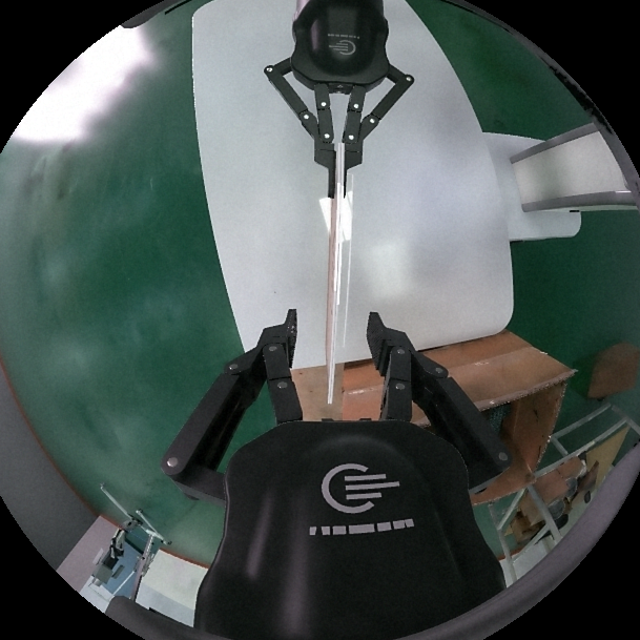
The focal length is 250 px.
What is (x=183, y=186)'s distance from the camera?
110.7 centimetres

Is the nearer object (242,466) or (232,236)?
(242,466)

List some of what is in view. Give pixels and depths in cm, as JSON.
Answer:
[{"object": "carton", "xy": [585, 373], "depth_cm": 93.5}]

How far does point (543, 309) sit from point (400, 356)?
1.592 meters

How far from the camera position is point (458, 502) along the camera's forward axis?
47 millimetres

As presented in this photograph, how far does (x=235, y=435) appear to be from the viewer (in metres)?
1.528

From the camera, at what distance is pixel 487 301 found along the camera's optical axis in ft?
1.377

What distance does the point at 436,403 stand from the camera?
0.100m

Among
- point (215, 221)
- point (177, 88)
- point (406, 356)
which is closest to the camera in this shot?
point (406, 356)

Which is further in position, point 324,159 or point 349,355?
point 349,355

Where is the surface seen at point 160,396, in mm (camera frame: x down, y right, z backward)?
(583, -1219, -1543)

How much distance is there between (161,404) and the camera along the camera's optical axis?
5.133 ft

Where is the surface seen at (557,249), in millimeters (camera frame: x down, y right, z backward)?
(-423, 1405, -931)

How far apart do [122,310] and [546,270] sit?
109.66 inches

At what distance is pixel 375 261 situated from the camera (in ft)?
1.413

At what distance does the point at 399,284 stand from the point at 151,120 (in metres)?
1.885

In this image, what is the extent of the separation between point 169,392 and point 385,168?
1.844 m

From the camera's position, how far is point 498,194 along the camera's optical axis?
0.358 m
